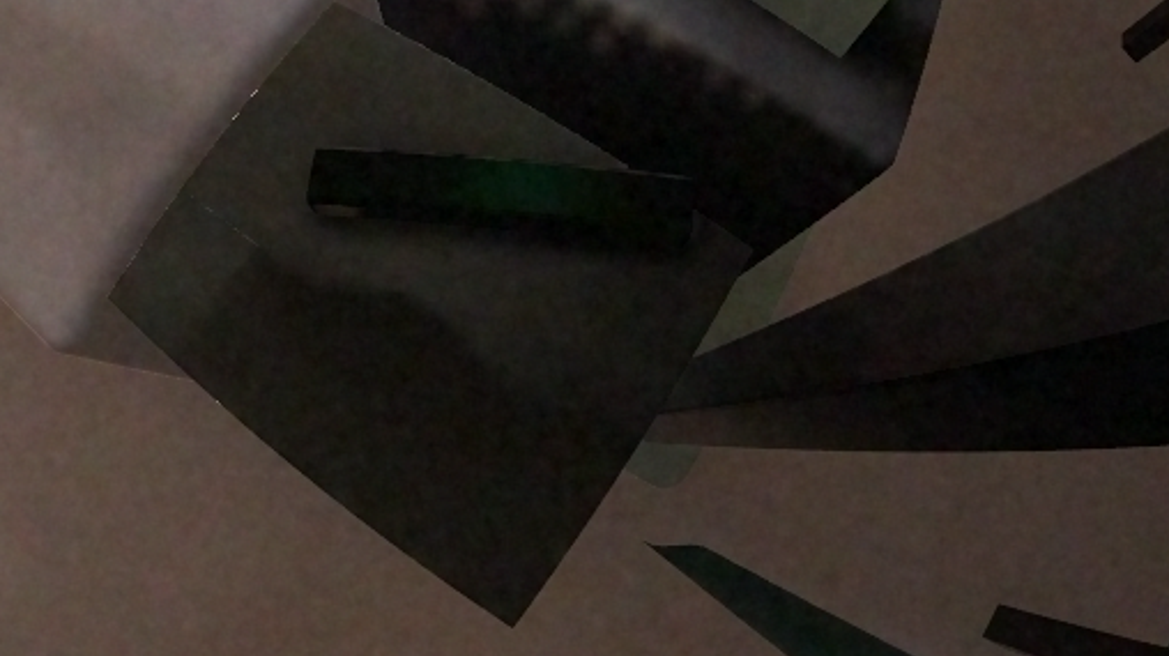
(1) For the dark bar, is its width over 4.3 centimetres?
[a] No
[b] Yes
Solution: [a] No
(2) Length of the dark bar (longest side)?
[a] 11 centimetres
[b] 7 centimetres
[c] 19 centimetres
Solution: [a] 11 centimetres
